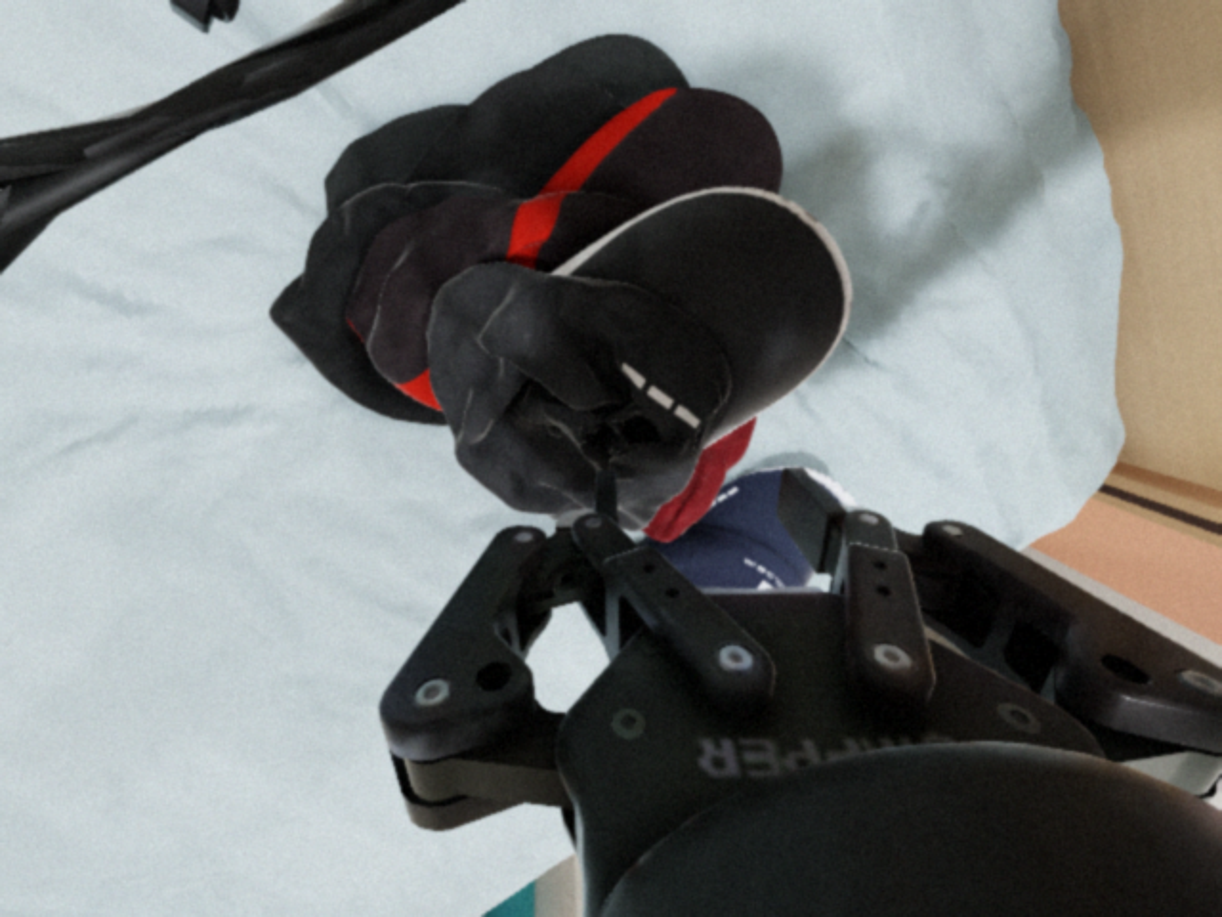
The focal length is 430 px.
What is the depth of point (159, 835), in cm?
45.4
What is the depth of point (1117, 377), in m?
0.43
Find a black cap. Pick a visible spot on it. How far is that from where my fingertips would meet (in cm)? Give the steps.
Where the fingertips would meet: pixel (696, 486), depth ≈ 17.1 cm
Black cap: pixel (506, 342), depth ≈ 21.1 cm
Forward = object depth − fingertip depth = 21.1 − 17.1 = 4.0 cm
Right of the fingertips ≈ -8.3 cm
Down from the fingertips ≈ -6.7 cm
Total distance = √(forward² + right² + down²) = √(4.0² + (-8.3)² + (-6.7)²) = 11.4 cm
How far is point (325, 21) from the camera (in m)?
0.07
